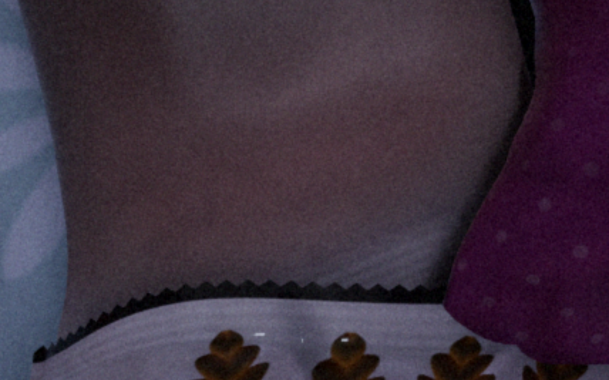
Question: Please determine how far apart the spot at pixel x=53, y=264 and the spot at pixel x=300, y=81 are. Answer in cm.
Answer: 5.4

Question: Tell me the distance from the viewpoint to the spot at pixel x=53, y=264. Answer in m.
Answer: 0.165

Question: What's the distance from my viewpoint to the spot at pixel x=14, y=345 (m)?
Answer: 0.165

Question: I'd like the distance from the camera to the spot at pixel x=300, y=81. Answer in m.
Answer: 0.139

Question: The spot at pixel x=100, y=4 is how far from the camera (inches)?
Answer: 5.4

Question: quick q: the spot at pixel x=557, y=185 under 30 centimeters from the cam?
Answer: yes

